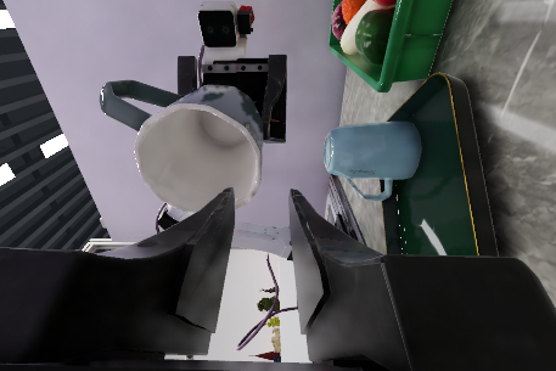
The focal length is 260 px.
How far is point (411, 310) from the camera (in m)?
0.031
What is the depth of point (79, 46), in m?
0.683
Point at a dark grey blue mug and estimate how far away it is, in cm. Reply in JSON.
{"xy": [213, 153], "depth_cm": 26.1}
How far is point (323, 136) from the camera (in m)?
0.811
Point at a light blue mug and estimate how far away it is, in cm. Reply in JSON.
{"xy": [385, 140], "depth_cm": 33.2}
